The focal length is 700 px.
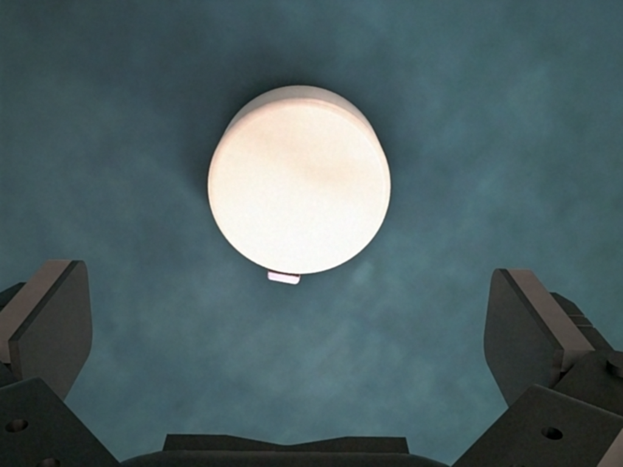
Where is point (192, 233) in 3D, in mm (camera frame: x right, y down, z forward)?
(-41, 0, 239)

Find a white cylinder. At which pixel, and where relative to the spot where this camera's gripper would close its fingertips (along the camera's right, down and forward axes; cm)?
(305,208), offset (0.3, -2.1, 5.2)

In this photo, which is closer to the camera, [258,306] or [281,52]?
[281,52]

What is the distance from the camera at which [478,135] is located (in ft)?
0.75

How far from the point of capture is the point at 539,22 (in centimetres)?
21.6

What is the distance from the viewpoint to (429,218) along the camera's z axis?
0.779 feet

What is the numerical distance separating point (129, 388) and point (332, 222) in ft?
0.35

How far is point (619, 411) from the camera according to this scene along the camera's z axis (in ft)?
0.31

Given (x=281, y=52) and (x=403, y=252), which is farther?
(x=403, y=252)

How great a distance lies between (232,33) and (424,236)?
0.09 meters

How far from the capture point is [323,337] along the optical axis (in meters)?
0.25

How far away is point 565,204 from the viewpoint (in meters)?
0.24

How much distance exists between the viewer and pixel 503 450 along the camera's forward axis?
3.06 inches

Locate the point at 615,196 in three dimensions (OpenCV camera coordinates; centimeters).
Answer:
(10.3, -1.3, 23.5)

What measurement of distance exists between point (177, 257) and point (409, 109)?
0.306 feet

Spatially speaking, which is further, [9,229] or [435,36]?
[9,229]

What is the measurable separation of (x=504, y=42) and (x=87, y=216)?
5.82 inches

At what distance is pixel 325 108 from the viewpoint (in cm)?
19.8
